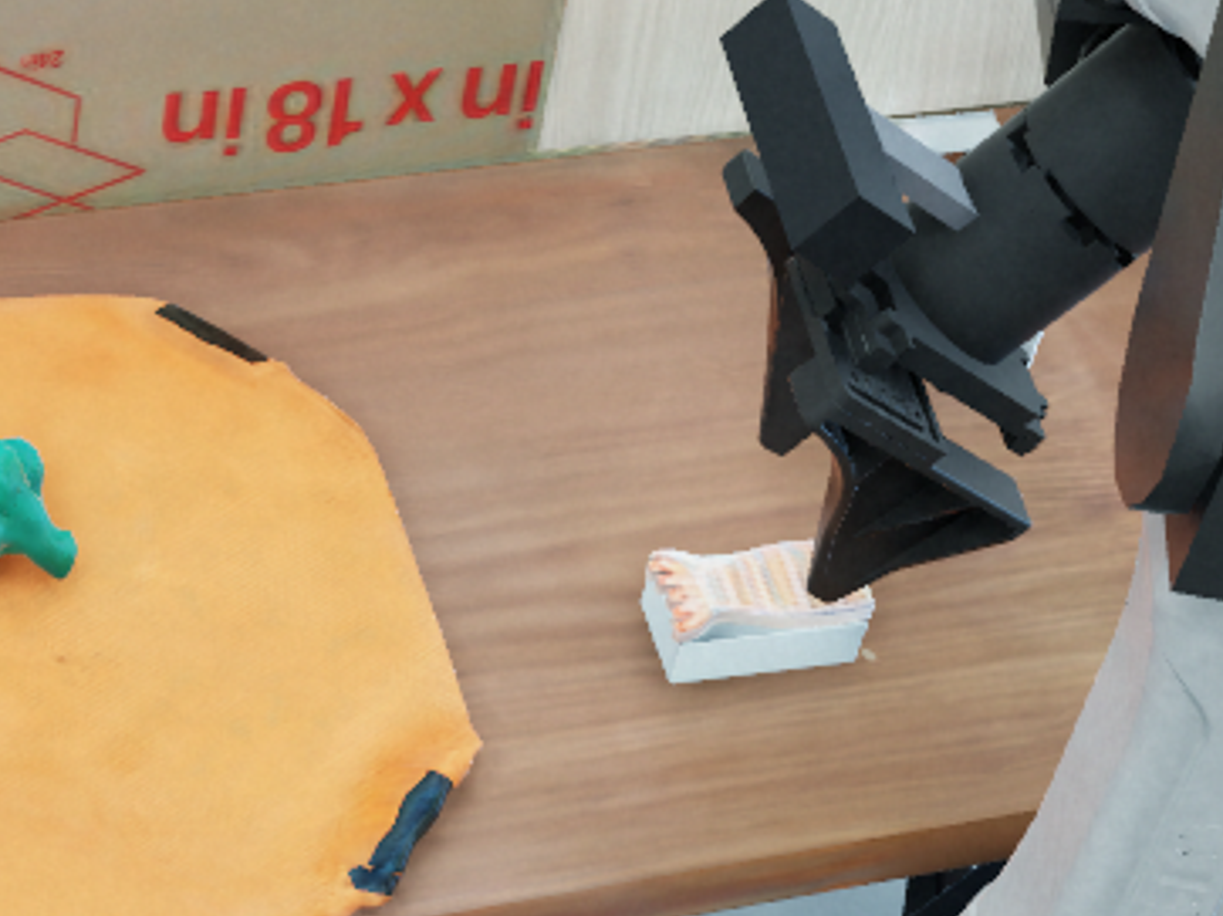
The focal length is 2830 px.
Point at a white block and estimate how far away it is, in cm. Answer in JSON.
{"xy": [734, 633], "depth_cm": 94.3}
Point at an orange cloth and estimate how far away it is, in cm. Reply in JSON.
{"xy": [234, 768], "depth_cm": 90.9}
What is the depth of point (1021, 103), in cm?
118.0
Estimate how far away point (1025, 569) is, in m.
1.007
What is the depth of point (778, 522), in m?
1.008
